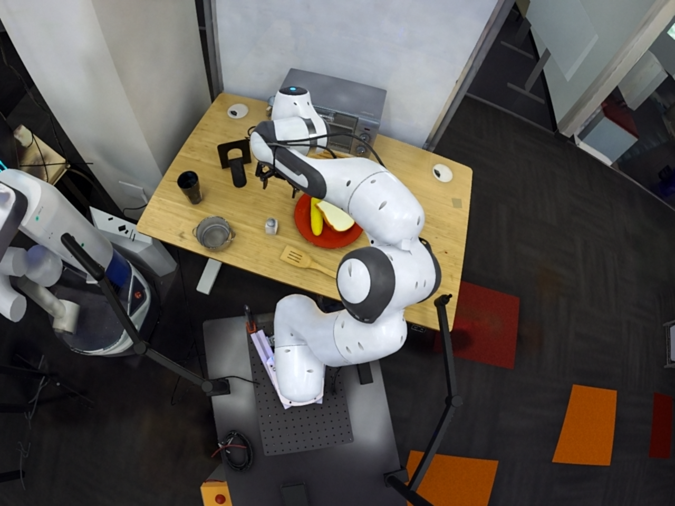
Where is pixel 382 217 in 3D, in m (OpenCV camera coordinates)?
(0.072, -0.056, 0.554)

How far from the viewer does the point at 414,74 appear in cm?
119.6

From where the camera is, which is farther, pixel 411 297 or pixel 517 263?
pixel 517 263

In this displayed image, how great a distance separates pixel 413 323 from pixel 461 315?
1.044 meters

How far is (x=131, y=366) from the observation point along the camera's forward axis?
5.537 ft

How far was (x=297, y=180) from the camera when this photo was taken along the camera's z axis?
0.652 meters

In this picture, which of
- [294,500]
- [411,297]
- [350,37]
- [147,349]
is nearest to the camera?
[411,297]

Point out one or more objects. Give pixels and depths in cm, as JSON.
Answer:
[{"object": "wooden slotted spatula", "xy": [308, 260], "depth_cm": 119.0}, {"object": "black cup", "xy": [193, 190], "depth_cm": 112.0}, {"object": "silver pot", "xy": [209, 236], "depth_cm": 117.9}, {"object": "black bookend", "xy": [236, 165], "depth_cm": 130.1}]

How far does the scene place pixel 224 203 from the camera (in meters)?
1.236

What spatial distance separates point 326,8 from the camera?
40.14 inches

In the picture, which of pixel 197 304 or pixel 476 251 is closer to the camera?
pixel 197 304

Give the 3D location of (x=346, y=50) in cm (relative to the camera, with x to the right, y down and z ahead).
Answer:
(3.3, -76.6, 117.0)

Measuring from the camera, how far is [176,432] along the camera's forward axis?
62.81 inches

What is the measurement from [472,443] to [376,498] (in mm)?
1066

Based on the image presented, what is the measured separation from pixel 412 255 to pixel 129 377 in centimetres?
184.2

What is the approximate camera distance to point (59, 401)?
4.955 feet

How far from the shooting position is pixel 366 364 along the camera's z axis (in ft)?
3.773

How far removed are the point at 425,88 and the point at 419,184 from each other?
391 millimetres
